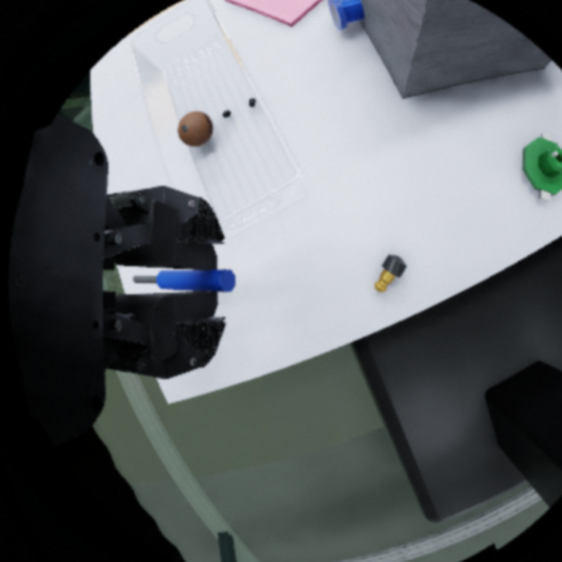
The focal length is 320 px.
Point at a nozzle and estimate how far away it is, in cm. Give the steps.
Pixel: (393, 268)
Edges: (377, 290), (399, 257)
Apparent size = sqrt((399 - 377)**2 + (290 - 257)**2) = 40 px
Physical size ~ 3.5 cm
Distance = focal length * physical size / apparent size = 320 * 3.5 / 40 = 28.0 cm
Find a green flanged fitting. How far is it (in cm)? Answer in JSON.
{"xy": [550, 161], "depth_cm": 24.4}
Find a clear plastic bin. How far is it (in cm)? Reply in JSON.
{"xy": [259, 173], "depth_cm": 29.6}
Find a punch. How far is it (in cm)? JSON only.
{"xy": [169, 281], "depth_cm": 20.4}
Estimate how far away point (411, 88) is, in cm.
27.4
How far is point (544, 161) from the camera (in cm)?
25.2
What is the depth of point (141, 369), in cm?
10.3
